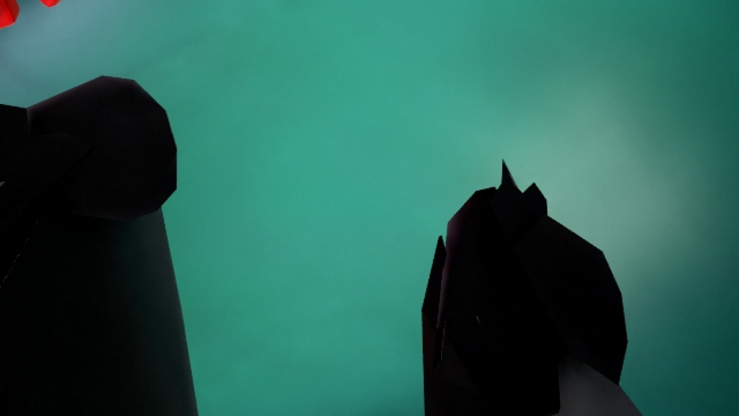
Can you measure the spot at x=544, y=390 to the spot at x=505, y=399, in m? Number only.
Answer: 0.003
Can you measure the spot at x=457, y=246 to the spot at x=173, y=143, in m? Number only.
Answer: 0.032
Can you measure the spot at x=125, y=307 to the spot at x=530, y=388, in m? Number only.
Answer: 0.034
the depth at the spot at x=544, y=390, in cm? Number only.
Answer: 7.3
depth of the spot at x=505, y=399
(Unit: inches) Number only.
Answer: 2.9
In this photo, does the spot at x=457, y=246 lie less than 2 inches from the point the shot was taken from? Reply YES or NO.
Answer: NO
